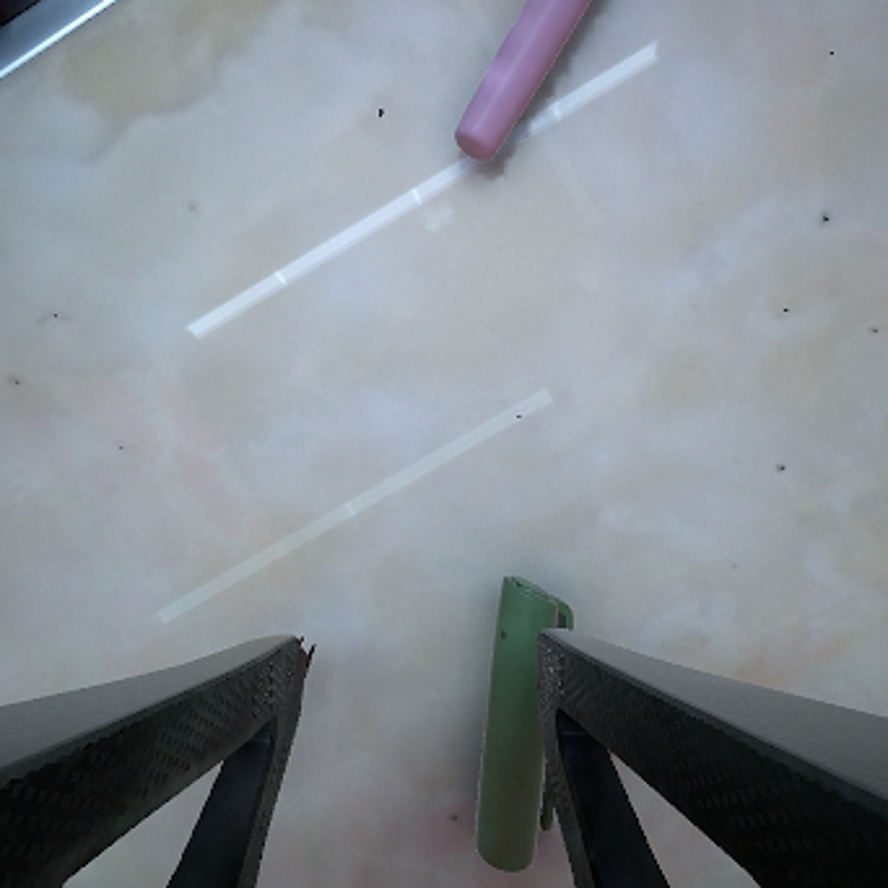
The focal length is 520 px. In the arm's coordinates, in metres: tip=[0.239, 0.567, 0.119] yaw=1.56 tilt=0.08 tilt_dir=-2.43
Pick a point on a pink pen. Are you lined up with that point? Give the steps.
Pink pen: pixel (510, 86)
Spot straight below the gripper: (428, 604)
Offset right in the picture ≈ 0.017 m
Offset up in the picture ≈ 0.109 m
Picture right, in the arm's axes = (cos(yaw), sin(yaw)) = (cos(1.56), sin(1.56)) = (0.011, 1.000)
Picture up, in the arm's axes = (-sin(yaw), cos(yaw)) = (-1.000, 0.011)
Move = offset right · picture right + offset up · picture up = 0.017 · (0.011, 1.000) + 0.109 · (-1.000, 0.011) = (-0.109, 0.018) m
Target = tip + move = (0.239, 0.567) + (-0.109, 0.018) = (0.130, 0.585) m
Length of the move = √((-0.109)² + 0.018²) = 0.110 m
Lined up (within 0.02 m)? 0.110 ≥ 0.02, so no
